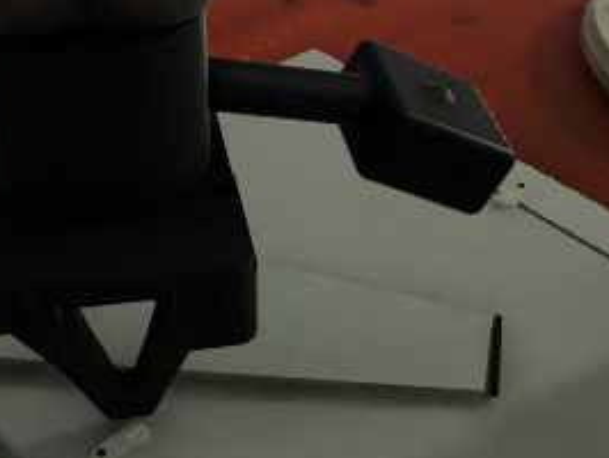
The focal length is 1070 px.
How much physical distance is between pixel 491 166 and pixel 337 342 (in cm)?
11.1

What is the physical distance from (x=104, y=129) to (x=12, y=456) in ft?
0.46

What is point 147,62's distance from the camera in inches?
9.59

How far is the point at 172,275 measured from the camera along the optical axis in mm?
249

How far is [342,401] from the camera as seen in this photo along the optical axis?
0.36 meters

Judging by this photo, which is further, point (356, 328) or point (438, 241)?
point (438, 241)

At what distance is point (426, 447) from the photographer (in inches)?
13.57

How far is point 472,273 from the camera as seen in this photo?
414 mm

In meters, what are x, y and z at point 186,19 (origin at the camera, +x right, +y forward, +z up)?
(-0.027, 0.250, 0.048)

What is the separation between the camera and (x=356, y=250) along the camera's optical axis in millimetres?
423

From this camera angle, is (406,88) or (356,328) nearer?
(406,88)

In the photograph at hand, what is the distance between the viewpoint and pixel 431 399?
0.36 metres

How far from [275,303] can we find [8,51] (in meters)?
0.17

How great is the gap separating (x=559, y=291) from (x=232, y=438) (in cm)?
14.3

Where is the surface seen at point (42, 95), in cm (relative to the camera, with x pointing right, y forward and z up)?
(-5.8, 24.2, 2.9)

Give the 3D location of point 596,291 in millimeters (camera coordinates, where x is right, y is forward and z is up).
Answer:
(113, 409, -24)

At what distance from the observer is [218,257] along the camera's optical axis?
0.833 ft

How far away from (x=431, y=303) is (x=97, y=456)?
0.435 ft

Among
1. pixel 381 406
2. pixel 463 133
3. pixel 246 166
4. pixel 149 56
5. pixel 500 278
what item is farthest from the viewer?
pixel 246 166

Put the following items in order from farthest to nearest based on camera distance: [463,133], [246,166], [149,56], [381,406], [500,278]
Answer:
[246,166] > [500,278] > [381,406] > [463,133] > [149,56]

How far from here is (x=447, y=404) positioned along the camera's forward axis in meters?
0.36

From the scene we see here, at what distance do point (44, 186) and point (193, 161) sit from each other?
0.04 meters

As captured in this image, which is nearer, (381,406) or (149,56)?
(149,56)
